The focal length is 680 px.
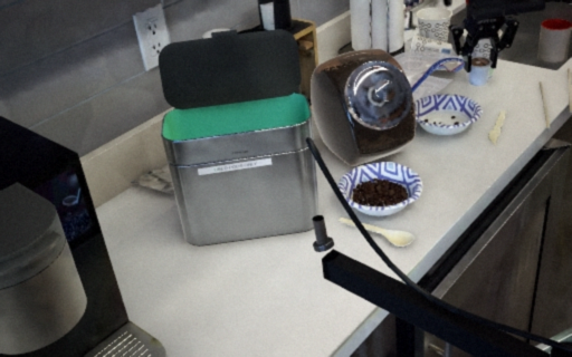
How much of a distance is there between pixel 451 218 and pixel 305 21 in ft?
1.865

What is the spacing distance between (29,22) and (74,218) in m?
0.435

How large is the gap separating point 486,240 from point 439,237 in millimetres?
116

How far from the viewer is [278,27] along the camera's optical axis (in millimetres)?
1442

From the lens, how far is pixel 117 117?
1.314 metres

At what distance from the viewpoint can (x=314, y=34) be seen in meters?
1.486

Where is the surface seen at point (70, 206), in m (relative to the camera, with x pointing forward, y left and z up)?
(0.843, 0.268, -0.036)

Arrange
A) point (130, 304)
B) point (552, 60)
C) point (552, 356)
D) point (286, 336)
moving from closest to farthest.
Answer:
point (552, 356) → point (286, 336) → point (130, 304) → point (552, 60)

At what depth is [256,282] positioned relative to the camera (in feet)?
3.563

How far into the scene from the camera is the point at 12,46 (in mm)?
1106

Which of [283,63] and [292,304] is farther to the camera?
[283,63]

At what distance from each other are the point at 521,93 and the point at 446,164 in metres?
0.350

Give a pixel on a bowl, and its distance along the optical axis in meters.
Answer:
(449, 108), 1.481 meters

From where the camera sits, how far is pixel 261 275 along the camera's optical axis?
43.32 inches

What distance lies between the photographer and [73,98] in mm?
1224

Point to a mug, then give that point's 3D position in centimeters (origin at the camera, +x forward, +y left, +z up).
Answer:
[561,30], at (195.4, -79.6, 42.8)

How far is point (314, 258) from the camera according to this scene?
3.683 ft

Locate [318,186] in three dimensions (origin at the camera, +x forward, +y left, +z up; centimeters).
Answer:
(129.8, -6.3, -1.6)

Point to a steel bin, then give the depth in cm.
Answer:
[237, 165], 109.4 cm

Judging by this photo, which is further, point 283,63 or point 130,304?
point 283,63
